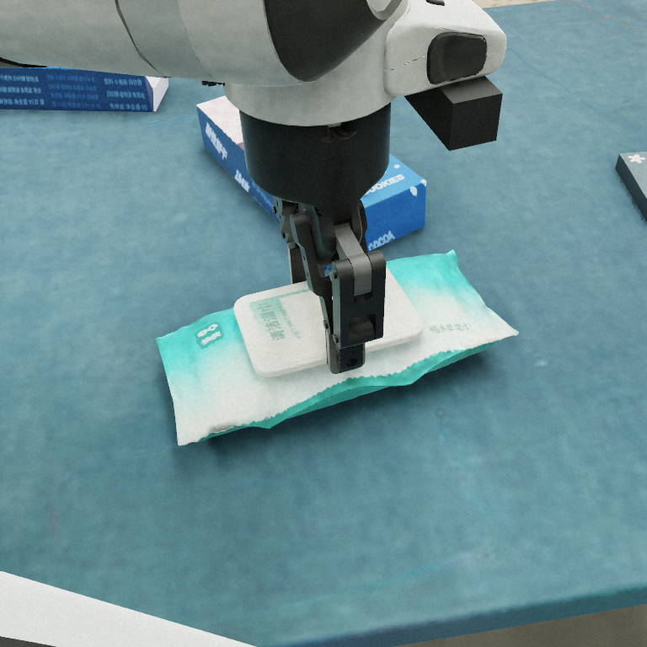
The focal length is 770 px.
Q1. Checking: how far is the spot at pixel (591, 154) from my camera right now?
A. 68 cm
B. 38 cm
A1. A

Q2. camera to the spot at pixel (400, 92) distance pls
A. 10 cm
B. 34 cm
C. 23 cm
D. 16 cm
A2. B

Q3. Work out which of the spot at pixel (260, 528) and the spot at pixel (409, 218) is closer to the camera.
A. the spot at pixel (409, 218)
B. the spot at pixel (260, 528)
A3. B

